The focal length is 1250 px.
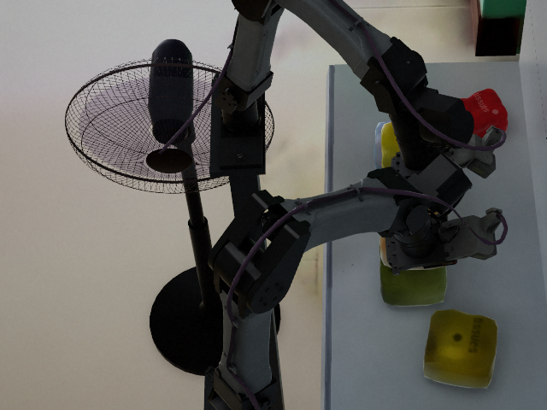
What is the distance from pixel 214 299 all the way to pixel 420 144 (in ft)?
4.726

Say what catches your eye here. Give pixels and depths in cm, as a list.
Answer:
- tissue pack (466, 350): 185.4 cm
- black wire floor fan (193, 348): 324.5 cm

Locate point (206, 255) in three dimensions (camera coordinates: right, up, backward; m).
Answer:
(-0.165, -0.125, -3.070)

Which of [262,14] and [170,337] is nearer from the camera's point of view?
[262,14]

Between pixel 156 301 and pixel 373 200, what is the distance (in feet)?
5.944

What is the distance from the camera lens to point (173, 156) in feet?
8.156

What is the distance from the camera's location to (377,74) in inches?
70.81

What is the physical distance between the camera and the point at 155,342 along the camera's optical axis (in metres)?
3.281

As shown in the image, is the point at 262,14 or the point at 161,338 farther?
the point at 161,338

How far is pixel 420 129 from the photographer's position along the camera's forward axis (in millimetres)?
1826

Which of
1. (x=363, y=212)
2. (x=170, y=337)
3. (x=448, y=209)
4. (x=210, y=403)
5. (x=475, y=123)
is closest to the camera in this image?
(x=363, y=212)

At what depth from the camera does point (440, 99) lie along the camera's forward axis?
1805mm

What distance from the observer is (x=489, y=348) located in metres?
1.856

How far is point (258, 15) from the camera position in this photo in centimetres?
188.1

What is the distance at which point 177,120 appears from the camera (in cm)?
252.2

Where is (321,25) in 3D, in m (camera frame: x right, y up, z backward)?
(0.070, 0.262, -1.823)

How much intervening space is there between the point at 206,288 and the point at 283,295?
162.3cm

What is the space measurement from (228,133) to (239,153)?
0.052 meters
